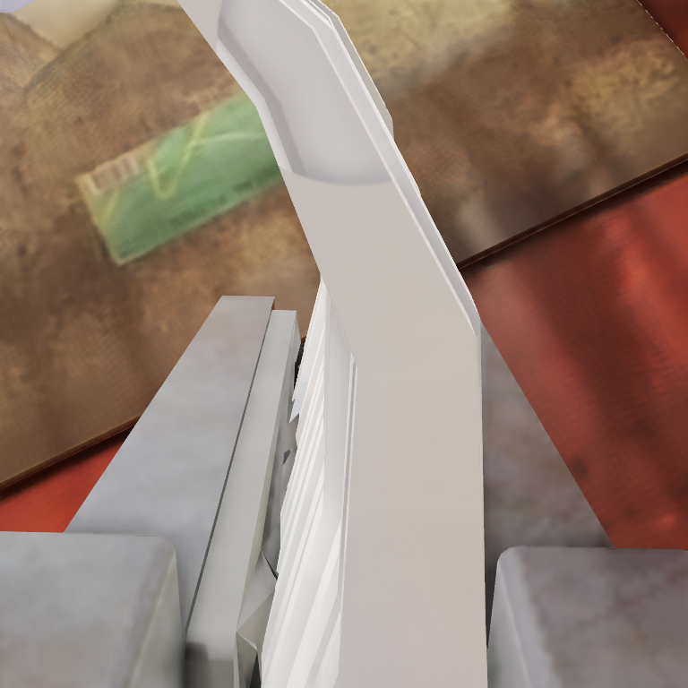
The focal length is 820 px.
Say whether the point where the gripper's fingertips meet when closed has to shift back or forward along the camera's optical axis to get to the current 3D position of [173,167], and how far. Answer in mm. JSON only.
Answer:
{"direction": "forward", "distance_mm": 200}

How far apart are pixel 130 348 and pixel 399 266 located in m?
0.238

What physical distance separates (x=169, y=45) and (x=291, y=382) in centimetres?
26.2

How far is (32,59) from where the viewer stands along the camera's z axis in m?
0.298

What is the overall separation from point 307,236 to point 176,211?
25.4cm

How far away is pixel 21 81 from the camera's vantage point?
0.295 meters

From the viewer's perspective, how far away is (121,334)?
9.82 inches

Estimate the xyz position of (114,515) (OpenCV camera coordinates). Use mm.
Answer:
(-11, 8, 39)

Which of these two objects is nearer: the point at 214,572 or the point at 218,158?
the point at 214,572

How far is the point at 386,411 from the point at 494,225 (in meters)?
0.233

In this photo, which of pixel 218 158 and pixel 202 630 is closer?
pixel 202 630

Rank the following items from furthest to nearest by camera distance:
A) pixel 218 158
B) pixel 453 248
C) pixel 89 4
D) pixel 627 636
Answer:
pixel 89 4 → pixel 218 158 → pixel 453 248 → pixel 627 636

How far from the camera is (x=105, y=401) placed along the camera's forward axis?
24.2 cm

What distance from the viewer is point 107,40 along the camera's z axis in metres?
0.296

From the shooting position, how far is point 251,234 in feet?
0.841

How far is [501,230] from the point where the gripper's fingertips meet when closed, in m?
0.184

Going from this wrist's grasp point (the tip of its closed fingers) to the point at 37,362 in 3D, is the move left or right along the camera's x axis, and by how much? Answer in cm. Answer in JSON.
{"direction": "left", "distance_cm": 9.4}

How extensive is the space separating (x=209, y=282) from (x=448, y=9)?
12.6 cm

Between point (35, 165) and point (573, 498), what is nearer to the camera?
point (573, 498)

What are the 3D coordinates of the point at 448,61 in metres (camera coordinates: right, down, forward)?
(0.035, -0.094, 0.271)

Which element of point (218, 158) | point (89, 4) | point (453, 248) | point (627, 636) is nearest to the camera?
point (627, 636)

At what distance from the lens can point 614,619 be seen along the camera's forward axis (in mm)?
26

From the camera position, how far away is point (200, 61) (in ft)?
0.939

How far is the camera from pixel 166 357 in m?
0.244

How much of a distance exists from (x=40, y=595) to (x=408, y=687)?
13mm

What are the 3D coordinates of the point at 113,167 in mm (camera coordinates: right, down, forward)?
(-77, -59, 274)

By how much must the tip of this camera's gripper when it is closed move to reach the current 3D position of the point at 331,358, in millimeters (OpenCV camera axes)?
(0, -3, -43)
